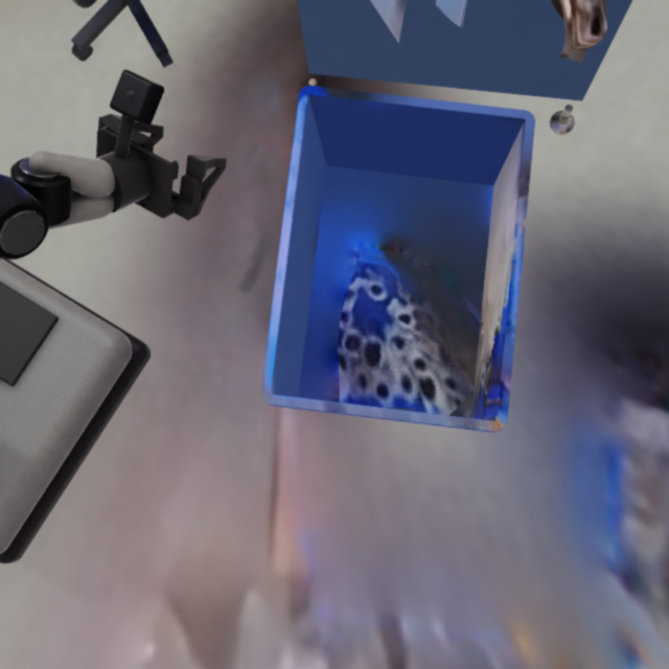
(1) Tell me the distance from the viewpoint to the spot at pixel (x=411, y=37). (in meters) Format: JSON
Solution: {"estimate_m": 1.66}
(2) Tell me the distance from the viewpoint to the spot at pixel (x=142, y=111). (in meters) Format: JSON
Solution: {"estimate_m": 0.89}
(3) Tell me the distance from the viewpoint to the spot at pixel (x=367, y=32). (in meters) Format: JSON
Solution: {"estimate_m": 1.66}
(4) Tell me the distance from the viewpoint to the spot at pixel (x=33, y=447). (in meters) Format: JSON
Solution: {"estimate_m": 1.60}
(5) Tell me the distance from the viewpoint to the spot at pixel (x=83, y=377). (in meters) Format: JSON
Solution: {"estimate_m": 1.62}
(6) Tell me the distance from the viewpoint to the spot at pixel (x=366, y=56). (in meters) Format: JSON
Solution: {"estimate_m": 1.75}
